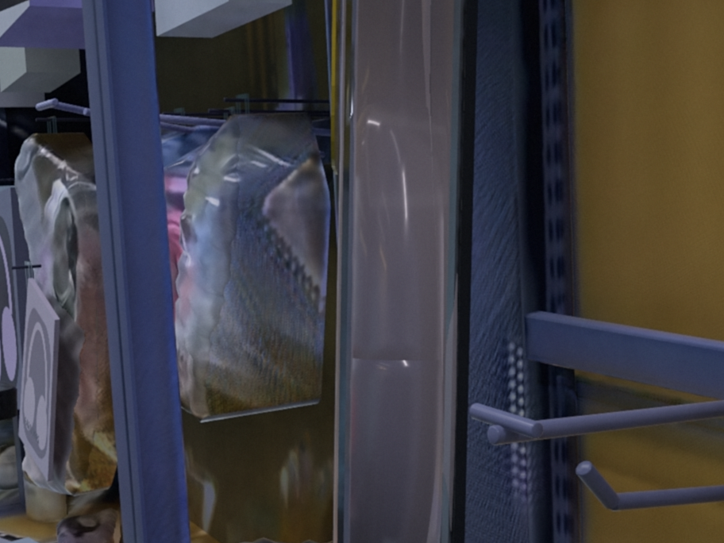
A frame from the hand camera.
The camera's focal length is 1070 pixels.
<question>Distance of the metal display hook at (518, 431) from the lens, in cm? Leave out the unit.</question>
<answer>32.0</answer>
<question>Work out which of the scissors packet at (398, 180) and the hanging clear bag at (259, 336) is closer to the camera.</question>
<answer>scissors packet</answer>
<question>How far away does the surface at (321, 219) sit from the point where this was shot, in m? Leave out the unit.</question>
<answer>0.722</answer>
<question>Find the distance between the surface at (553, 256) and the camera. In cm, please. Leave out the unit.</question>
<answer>70.5</answer>
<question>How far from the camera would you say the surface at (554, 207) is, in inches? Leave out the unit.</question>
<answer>27.5</answer>
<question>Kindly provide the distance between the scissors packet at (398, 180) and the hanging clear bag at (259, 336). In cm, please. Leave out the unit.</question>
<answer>62.9</answer>
